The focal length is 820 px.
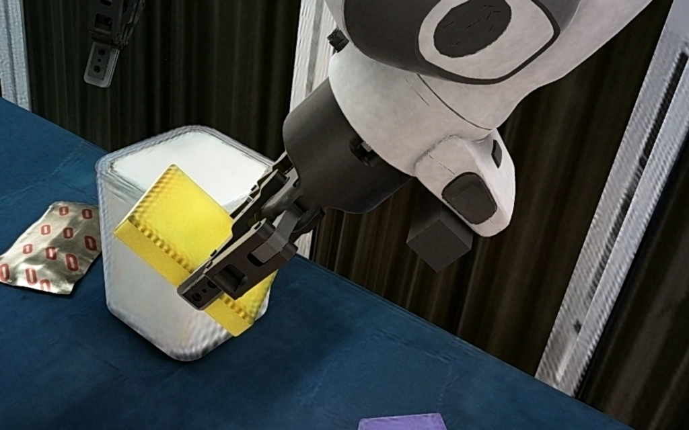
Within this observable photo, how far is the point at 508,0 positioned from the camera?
1.024ft

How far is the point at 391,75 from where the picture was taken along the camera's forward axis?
0.404 m

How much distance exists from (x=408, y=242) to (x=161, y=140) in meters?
0.408

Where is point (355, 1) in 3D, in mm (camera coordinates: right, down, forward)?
(4, -81, 311)

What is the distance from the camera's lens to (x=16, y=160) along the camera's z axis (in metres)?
1.022

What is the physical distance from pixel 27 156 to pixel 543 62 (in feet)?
2.676

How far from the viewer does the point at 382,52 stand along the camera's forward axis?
328 millimetres

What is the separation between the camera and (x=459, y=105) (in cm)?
40.1

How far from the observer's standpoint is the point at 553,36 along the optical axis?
1.136ft

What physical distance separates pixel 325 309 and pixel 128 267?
0.220 m

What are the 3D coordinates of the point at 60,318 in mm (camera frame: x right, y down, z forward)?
(-279, 102, 804)

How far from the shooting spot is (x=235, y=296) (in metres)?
0.469

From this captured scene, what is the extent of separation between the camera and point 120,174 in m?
0.723

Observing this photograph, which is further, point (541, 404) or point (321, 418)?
point (541, 404)

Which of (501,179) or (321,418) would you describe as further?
(321,418)

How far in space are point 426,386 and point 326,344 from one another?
0.356ft

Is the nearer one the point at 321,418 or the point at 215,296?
the point at 215,296
